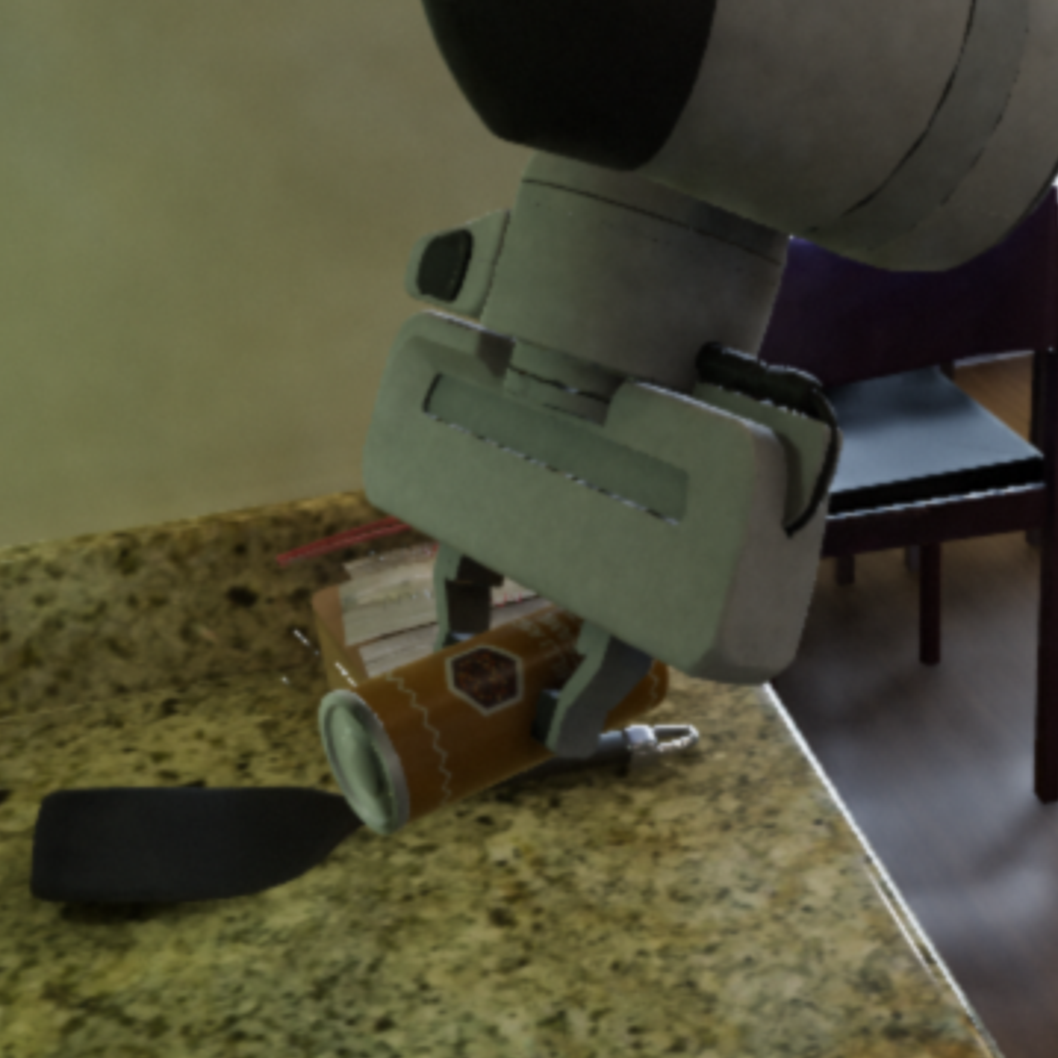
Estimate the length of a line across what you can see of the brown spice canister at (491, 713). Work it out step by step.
Real span ≈ 4.8 cm
Opposite edges: (460, 642), (518, 774)
Apparent span = √((518 - 460)² + (774 - 642)²) = 144 px
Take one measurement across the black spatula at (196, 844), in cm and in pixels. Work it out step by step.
Real span ≈ 14.6 cm
Opposite edges: (33, 844), (338, 844)
Apparent span = 338 - 33 = 305 px
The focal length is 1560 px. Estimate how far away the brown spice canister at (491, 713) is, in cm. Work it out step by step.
Depth = focal length · real span / apparent span = 1560 · 4.8 / 144 = 52.0 cm
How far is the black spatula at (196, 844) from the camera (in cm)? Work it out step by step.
Depth = focal length · real span / apparent span = 1560 · 14.6 / 305 = 74.7 cm
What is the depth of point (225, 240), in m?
0.837
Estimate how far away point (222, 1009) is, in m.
0.693
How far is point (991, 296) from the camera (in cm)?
183.9
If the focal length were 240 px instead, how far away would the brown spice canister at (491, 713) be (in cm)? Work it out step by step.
Depth = focal length · real span / apparent span = 240 · 4.8 / 144 = 8.0 cm
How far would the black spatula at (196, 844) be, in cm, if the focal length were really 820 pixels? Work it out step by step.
Depth = focal length · real span / apparent span = 820 · 14.6 / 305 = 39.3 cm
